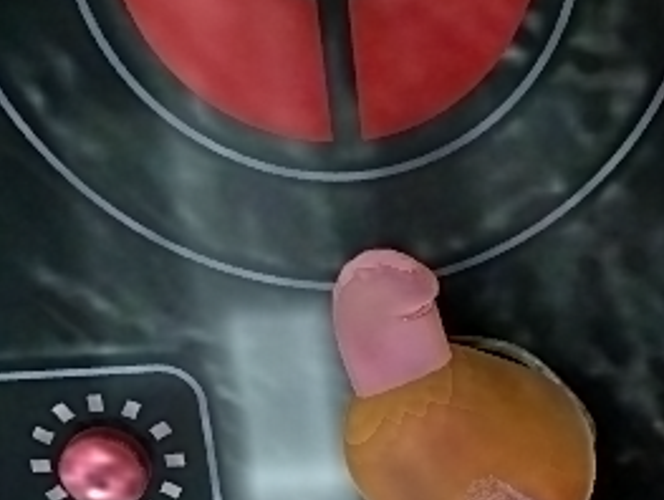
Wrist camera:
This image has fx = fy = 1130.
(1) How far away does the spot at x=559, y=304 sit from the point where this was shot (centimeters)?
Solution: 14.7
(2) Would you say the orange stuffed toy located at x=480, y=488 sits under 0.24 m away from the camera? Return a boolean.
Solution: True
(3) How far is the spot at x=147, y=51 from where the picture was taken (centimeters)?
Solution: 14.1
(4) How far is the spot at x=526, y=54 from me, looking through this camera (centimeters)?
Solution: 13.6
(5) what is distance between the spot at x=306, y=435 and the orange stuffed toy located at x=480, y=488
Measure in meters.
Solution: 0.037
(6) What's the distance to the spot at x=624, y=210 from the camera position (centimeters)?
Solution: 14.1
